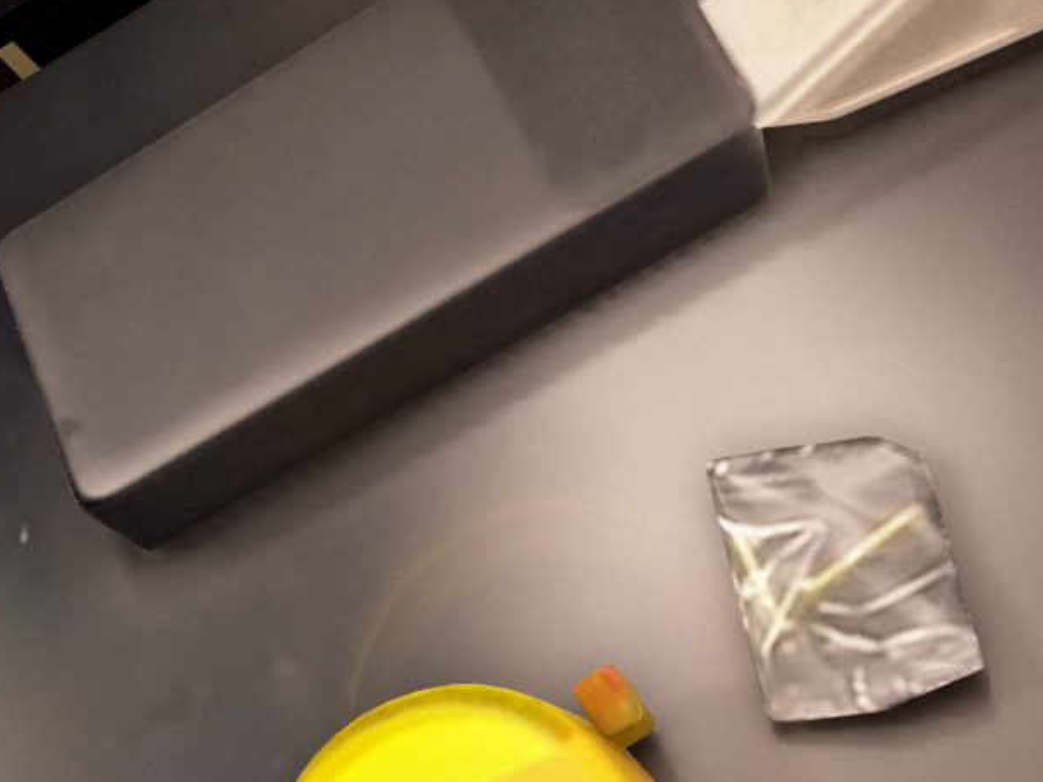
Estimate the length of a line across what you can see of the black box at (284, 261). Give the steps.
Real size: about 14.7 cm
Opposite edges: (42, 401), (705, 20)
Size in pixels = sqrt((705 - 42)^2 + (401 - 20)^2) = 765 px
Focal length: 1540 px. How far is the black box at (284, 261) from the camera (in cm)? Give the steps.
Distance from the camera = focal length * real size / size in pixels = 1540 * 14.7 / 765 = 29.6 cm
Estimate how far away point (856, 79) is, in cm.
27.7
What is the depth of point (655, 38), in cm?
28.9
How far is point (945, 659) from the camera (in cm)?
25.6
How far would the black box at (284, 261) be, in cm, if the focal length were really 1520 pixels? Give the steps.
Distance from the camera = focal length * real size / size in pixels = 1520 * 14.7 / 765 = 29.2 cm
